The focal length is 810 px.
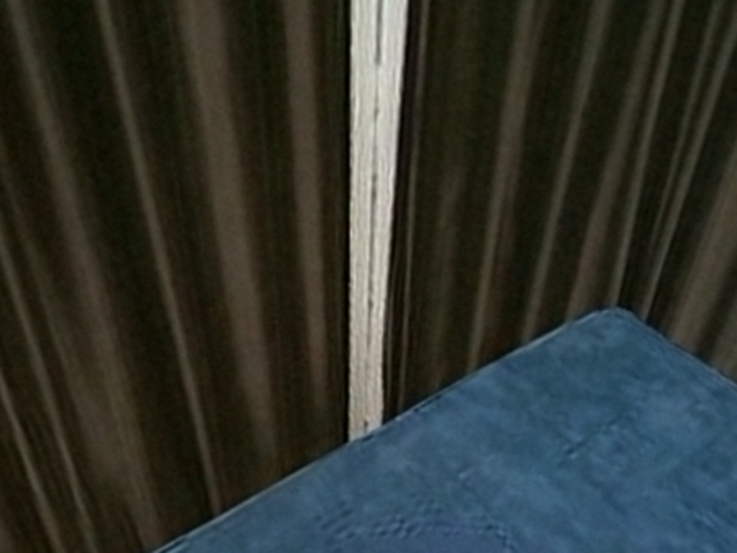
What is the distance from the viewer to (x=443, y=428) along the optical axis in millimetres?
470

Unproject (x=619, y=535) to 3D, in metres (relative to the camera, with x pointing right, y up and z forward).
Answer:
(0.131, -0.139, 0.413)

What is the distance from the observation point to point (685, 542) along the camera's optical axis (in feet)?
1.346

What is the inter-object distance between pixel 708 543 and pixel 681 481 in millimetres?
41

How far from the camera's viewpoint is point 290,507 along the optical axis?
1.385 ft

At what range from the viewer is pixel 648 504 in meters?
0.429

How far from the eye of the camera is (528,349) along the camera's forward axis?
20.73 inches

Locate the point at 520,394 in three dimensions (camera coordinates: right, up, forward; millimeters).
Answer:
(94, -77, 494)

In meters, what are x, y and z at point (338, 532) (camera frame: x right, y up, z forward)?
(-0.016, -0.137, 0.411)

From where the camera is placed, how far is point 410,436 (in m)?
0.464

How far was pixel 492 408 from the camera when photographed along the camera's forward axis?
0.484 metres

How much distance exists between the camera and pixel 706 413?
19.04 inches

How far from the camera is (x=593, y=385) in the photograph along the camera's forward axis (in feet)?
1.644
